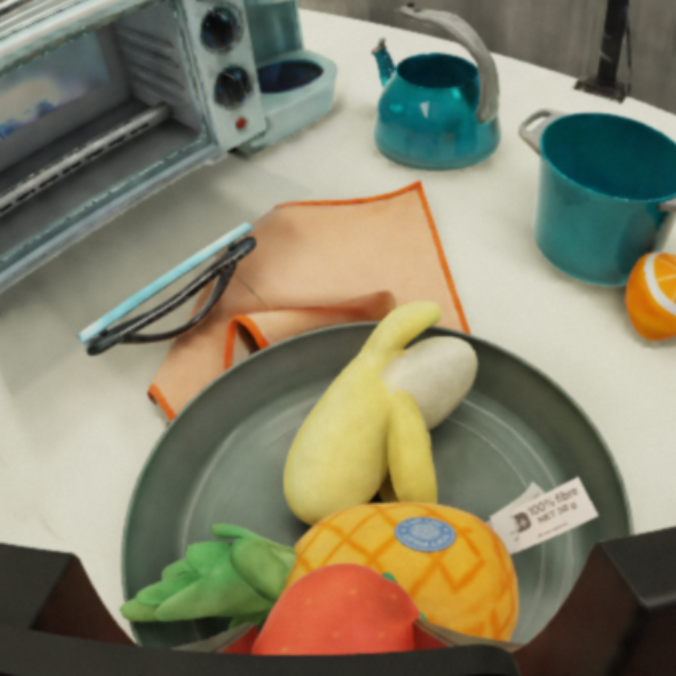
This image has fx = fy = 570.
The distance of the teal kettle located at (x=462, y=98) from the yellow stuffed banana located at (x=406, y=388) is about 29.4 cm.
In camera coordinates, the yellow stuffed banana located at (x=406, y=388) has a depth of 27.1 cm.
Given the teal pot located at (x=595, y=229) and pixel (x=531, y=540), the farther one from the lens is the teal pot located at (x=595, y=229).
The distance between the lens and the teal kettle located at (x=462, y=98) is 44.3 cm.
Seen from the camera, pixel (x=649, y=15) lies at a depth of 55.4 cm.
